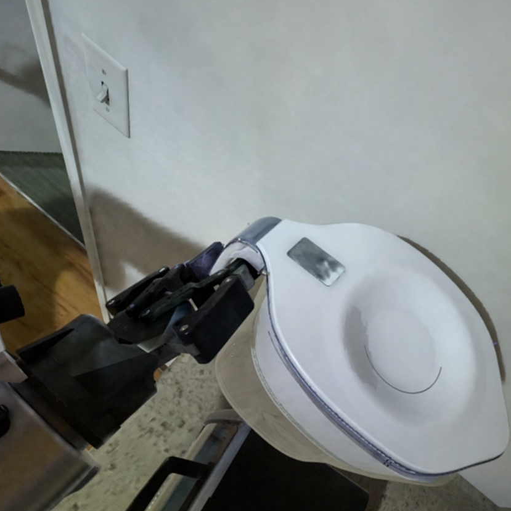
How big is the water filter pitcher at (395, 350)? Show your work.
Physical size ≈ 21.0 cm
Edge pixels: (281, 220), (490, 458)
Size in the image = √((490 - 281)² + (458 - 220)²) = 317 px
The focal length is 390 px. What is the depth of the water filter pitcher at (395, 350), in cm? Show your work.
Depth = focal length × physical size / size in the image = 390 × 21.0 / 317 = 25.8 cm
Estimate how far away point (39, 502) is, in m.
0.206
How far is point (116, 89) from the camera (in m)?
0.488
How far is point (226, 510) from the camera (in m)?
0.436
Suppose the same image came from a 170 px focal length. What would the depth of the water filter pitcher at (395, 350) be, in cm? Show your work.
Depth = focal length × physical size / size in the image = 170 × 21.0 / 317 = 11.3 cm
